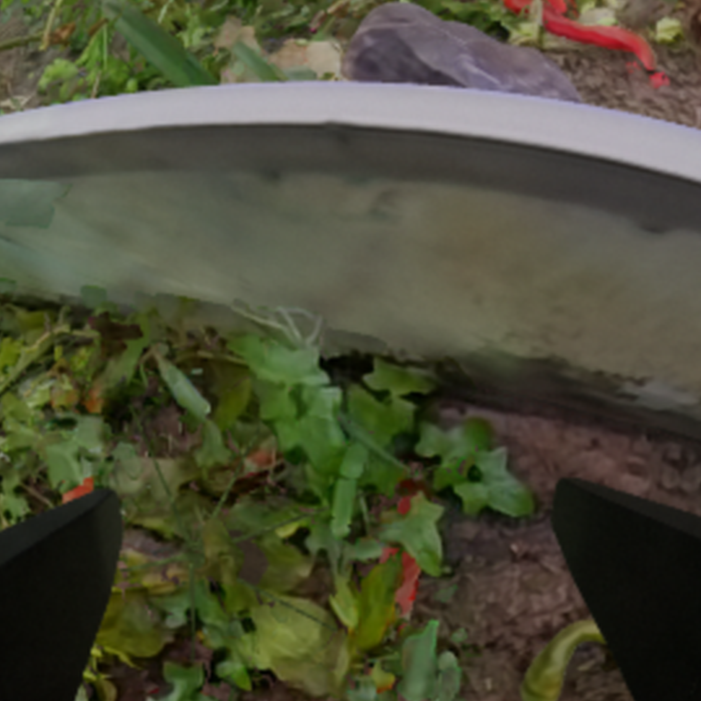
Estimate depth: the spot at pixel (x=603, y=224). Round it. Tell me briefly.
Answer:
Around 0.11 metres.
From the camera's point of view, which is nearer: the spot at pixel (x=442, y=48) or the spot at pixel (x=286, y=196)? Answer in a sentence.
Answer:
The spot at pixel (x=286, y=196) is nearer the lens.
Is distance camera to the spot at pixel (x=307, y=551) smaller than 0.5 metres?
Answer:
Yep.
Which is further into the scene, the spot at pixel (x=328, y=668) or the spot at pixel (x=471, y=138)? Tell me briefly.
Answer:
Probably the spot at pixel (x=328, y=668).
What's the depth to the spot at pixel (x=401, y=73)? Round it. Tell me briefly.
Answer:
Roughly 0.25 metres.
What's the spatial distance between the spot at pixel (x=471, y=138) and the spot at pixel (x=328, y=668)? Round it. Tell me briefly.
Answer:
Best guess: 0.21 metres.
